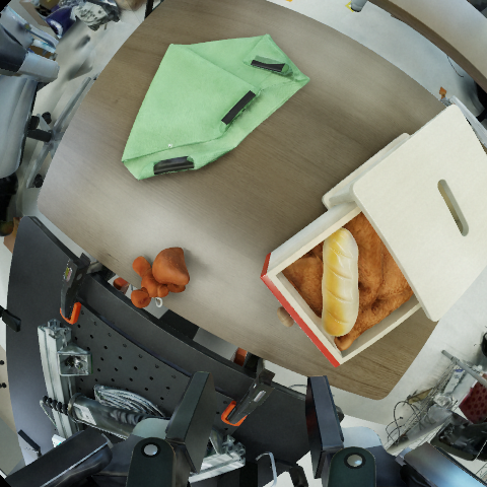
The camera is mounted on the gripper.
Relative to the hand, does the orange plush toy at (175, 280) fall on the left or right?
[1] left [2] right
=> 1
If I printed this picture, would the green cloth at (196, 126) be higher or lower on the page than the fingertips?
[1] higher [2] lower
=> 1
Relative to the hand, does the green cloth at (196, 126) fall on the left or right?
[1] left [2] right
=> 1
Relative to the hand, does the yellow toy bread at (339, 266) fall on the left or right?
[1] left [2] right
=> 2
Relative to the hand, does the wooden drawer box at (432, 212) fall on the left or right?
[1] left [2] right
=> 2
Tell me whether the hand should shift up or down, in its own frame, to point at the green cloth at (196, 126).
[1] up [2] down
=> 1
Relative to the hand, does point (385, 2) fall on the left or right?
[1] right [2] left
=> 1
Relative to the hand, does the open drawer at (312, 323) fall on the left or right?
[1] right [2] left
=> 1
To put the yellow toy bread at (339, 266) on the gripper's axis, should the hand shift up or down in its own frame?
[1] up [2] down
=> 1
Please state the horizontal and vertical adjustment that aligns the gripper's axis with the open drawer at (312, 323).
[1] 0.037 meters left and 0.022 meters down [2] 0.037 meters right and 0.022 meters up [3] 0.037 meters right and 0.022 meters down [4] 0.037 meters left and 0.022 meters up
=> 3
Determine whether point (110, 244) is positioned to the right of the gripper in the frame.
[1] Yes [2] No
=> 2
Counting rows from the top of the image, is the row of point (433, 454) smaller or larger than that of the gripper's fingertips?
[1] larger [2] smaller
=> 1
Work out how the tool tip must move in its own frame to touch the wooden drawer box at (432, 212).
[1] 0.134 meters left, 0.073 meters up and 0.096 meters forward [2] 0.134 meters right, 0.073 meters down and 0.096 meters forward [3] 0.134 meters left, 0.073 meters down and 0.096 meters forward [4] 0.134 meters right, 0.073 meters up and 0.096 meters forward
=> 4
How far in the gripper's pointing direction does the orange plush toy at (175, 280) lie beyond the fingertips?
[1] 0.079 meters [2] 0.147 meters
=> 2
